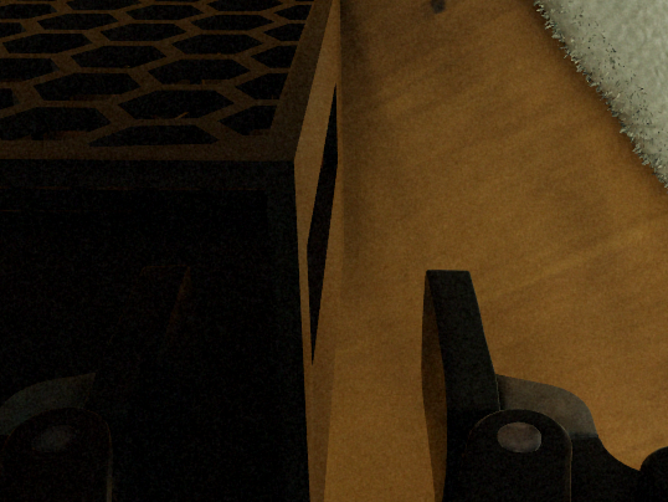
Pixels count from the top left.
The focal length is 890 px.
How far is the spot at (x=533, y=109) from me, looking through this camera? Use metres. Answer in a sentence. Answer: Looking through the camera, the spot at (x=533, y=109) is about 0.245 meters away.
Give the depth of the spot at (x=188, y=173) relative to the camera. Use metres. Answer in a sentence. Answer: The photo places the spot at (x=188, y=173) at a depth of 0.111 meters.
The spot at (x=267, y=495) nearer to the lens than the spot at (x=306, y=425)? Answer: No
camera to the spot at (x=492, y=82) distance pls
Use metres. Answer in a sentence. Answer: The spot at (x=492, y=82) sits 0.241 meters from the camera.
